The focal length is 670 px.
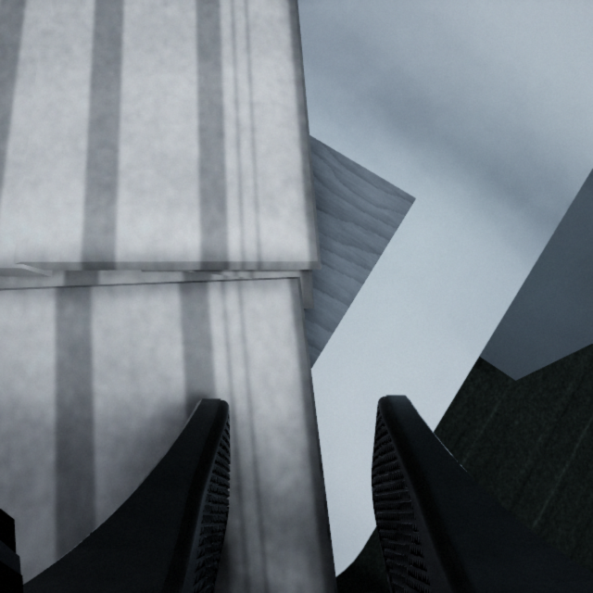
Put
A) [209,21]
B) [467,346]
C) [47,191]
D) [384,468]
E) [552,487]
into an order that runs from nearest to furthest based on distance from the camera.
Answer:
1. [384,468]
2. [47,191]
3. [209,21]
4. [467,346]
5. [552,487]

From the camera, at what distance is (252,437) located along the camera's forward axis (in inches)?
5.64

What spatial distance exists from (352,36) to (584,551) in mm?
922

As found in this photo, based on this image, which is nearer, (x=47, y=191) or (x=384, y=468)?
(x=384, y=468)

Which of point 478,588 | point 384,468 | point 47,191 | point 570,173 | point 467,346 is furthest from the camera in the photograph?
point 570,173

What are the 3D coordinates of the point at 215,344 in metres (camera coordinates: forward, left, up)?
(0.148, 0.018, -0.011)

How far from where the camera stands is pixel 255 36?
0.592 feet

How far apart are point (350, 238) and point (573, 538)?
0.98 metres

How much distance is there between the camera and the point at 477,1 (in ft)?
1.13

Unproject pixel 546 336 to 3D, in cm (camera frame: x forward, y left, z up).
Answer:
(85.7, -32.0, -5.2)

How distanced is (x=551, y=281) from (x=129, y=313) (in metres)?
0.69

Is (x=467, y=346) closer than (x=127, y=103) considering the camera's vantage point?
No

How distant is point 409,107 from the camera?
0.32 metres

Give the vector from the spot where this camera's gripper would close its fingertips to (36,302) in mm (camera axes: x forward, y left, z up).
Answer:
(5, 57, 27)

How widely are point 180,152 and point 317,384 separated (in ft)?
0.41

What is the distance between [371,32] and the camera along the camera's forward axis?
328 millimetres

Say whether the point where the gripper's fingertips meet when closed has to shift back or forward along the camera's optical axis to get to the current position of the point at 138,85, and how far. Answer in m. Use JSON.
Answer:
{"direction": "forward", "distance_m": 0.030}

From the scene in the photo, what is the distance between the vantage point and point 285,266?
0.16 meters

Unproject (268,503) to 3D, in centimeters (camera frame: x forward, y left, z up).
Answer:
(14.0, 0.6, -4.3)

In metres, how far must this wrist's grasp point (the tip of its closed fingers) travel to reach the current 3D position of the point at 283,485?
0.01

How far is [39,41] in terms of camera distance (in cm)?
17.0

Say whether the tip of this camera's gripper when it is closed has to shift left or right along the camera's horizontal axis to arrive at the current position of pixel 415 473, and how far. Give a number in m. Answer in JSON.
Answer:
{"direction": "right", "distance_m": 0.018}

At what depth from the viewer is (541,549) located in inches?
3.41

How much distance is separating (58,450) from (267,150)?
0.281 ft

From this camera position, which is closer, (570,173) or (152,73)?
(152,73)

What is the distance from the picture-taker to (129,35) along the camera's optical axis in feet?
0.57

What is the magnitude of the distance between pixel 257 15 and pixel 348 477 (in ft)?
0.54
